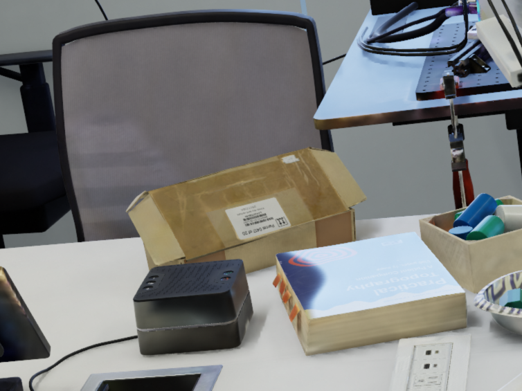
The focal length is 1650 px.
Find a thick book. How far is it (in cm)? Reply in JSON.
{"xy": [323, 297], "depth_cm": 191.2}
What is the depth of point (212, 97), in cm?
261.6
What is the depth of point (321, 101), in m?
2.528
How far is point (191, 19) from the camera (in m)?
2.617
